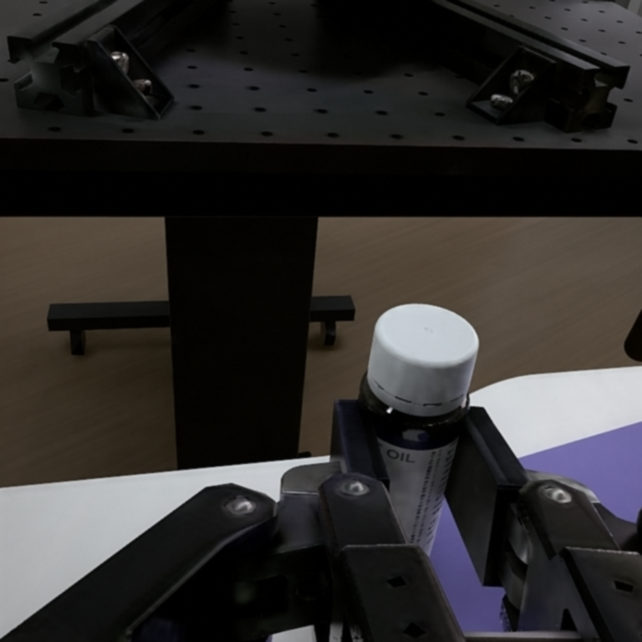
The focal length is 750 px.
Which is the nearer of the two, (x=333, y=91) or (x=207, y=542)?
(x=207, y=542)

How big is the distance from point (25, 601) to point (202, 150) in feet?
0.657

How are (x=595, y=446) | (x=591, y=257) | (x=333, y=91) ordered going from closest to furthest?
(x=595, y=446)
(x=333, y=91)
(x=591, y=257)

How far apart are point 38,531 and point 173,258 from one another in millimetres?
240

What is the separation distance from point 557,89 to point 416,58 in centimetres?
10.4

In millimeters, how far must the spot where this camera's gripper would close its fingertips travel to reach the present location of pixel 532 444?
88

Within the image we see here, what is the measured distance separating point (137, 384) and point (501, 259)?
3.033ft

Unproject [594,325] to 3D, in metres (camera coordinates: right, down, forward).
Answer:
(0.585, 0.010, 1.609)

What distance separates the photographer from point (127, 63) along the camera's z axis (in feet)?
1.115

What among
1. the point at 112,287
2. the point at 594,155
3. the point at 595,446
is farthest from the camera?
the point at 112,287

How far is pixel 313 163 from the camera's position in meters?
0.336

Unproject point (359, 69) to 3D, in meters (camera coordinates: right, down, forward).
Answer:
(0.022, -0.141, 0.423)

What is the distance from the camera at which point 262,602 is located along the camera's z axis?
119mm

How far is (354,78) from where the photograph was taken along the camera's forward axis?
1.343 feet

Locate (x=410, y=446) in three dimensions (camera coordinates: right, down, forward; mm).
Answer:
(19, 26, 155)

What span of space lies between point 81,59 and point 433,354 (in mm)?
244

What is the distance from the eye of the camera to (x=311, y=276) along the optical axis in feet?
1.463

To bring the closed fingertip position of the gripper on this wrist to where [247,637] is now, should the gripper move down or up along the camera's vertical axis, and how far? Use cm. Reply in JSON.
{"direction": "down", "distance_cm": 2.1}

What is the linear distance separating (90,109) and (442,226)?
5.363ft

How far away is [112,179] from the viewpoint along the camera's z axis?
0.329 meters

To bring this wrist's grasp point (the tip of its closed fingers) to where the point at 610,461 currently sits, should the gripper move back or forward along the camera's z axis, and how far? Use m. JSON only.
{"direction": "forward", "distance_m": 0.066}

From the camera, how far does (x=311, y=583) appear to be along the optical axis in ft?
0.406

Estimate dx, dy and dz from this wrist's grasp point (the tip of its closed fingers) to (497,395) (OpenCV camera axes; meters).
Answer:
(0.042, -0.002, 0.090)

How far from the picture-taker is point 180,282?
434 mm

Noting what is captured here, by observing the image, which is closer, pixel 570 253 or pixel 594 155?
pixel 594 155

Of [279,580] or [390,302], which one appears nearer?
[279,580]

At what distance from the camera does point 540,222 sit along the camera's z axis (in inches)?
77.72
